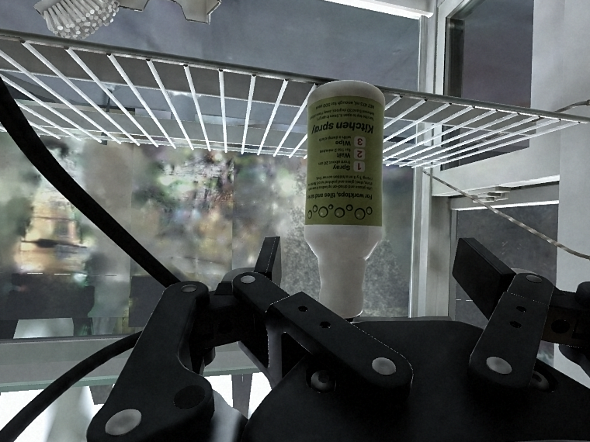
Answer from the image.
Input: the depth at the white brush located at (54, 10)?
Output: About 340 mm.
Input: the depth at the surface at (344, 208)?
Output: About 242 mm.
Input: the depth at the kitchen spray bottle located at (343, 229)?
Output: About 240 mm.
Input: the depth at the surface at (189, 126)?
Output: About 462 mm.
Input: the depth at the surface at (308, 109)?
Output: About 272 mm.
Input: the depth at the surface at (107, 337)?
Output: About 511 mm.
